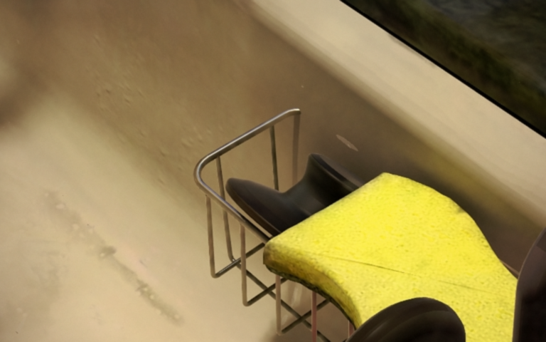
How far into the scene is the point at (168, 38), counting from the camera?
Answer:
723 millimeters.
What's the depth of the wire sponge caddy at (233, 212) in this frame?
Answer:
620 millimeters.
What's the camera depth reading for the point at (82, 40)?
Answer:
788 millimeters.
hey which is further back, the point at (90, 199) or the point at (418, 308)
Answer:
The point at (90, 199).
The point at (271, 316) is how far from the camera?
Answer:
745 millimeters.
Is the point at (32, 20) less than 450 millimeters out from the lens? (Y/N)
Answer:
N.
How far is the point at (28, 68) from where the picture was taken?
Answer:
852 millimeters.
